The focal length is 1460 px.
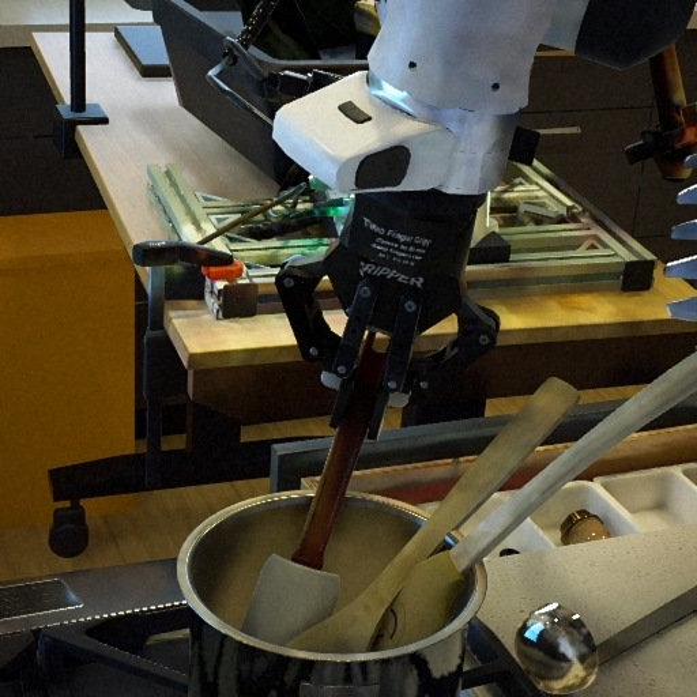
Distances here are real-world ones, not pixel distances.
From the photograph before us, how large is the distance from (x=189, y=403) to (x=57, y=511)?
1.005ft

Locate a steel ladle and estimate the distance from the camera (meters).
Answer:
[538,641], 0.924 meters

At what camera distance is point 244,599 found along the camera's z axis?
87.9 cm

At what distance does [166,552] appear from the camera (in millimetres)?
2715

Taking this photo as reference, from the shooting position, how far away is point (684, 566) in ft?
3.60

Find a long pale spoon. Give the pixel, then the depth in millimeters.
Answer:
(432, 594), 811 millimeters

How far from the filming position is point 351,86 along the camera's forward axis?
0.77 meters

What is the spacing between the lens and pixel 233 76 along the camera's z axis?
1732mm

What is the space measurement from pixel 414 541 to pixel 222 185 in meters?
1.07

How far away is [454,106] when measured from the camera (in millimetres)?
732

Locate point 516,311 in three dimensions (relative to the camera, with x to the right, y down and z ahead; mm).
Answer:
(182, -41, 1579)

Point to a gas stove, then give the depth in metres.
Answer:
[98,640], 0.915 metres

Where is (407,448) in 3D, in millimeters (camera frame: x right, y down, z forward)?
(55, 93, 1357)

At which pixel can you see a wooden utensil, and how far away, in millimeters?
[346, 633], 820 millimeters

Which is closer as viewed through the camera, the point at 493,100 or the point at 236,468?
the point at 493,100

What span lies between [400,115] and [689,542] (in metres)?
0.53

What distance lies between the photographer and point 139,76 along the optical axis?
7.363 ft

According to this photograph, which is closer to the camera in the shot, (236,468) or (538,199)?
(538,199)

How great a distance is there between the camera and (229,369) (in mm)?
1457

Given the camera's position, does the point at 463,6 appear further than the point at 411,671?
No

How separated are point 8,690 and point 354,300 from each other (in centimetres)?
33.2
